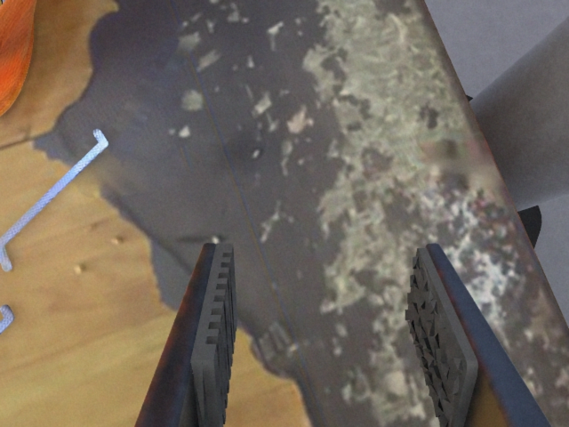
Query: so is pixel (28,19) left of the tool tip or what
Result: Yes
Query: depth from camera for the tension wrench near (8,268)
In cm, please.
Result: Approx. 23.2 cm
Query: After a 8 cm push forward along its pointing axis, is the end effector still shy of pixel (4,233)?
Result: Yes
